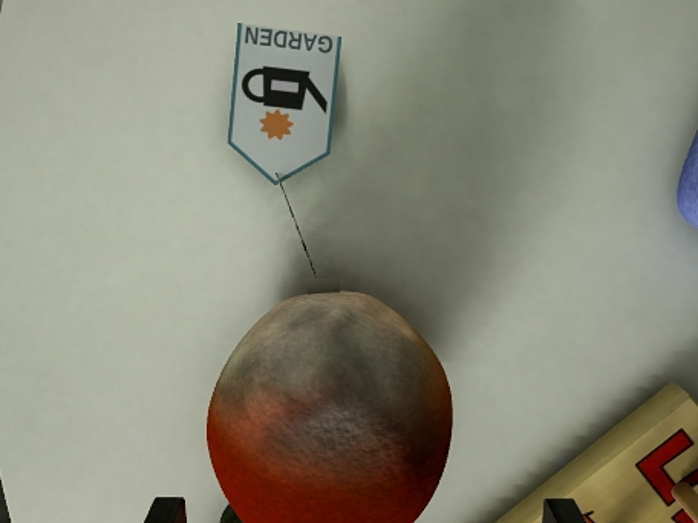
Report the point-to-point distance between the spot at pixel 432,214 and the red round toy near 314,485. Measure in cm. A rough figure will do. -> 10 cm
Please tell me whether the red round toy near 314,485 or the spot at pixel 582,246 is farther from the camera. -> the spot at pixel 582,246
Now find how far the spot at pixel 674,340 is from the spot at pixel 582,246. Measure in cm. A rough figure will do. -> 5 cm
